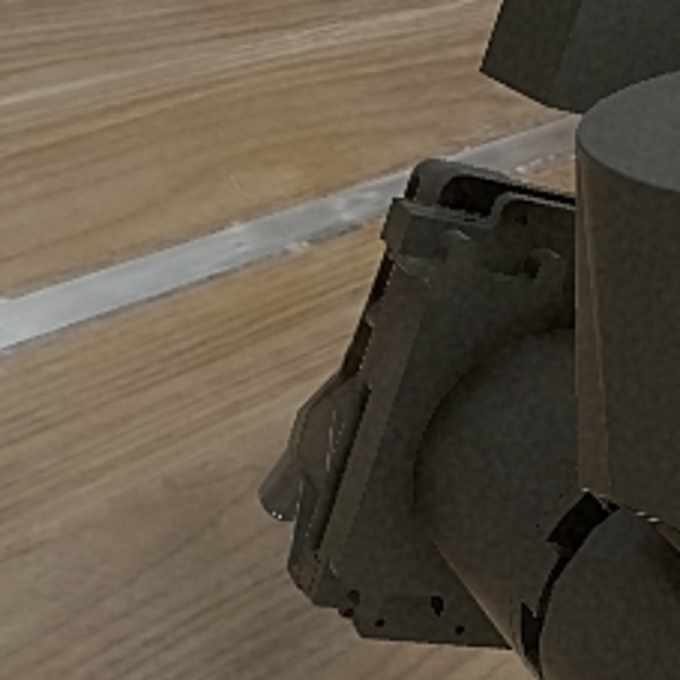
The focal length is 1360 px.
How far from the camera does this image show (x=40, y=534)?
0.412 meters

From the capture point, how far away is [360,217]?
0.562 metres

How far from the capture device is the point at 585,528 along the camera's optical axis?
0.751 ft

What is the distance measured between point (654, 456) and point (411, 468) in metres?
0.102

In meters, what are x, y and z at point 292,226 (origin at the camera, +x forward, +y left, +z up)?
(0.544, 0.019, 0.045)

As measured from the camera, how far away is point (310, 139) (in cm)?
58.3

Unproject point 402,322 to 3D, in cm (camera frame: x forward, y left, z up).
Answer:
(26.6, -1.2, 0.3)

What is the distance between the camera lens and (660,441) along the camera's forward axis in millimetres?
173

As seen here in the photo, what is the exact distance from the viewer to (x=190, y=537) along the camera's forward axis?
431 millimetres

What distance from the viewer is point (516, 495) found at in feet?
0.780

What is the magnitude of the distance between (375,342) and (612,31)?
0.306 ft

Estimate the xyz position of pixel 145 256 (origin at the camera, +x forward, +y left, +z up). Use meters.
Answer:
(0.504, 0.073, 0.031)

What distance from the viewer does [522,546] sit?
0.232 m

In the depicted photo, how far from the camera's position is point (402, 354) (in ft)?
0.867

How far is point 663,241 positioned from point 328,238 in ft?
1.281
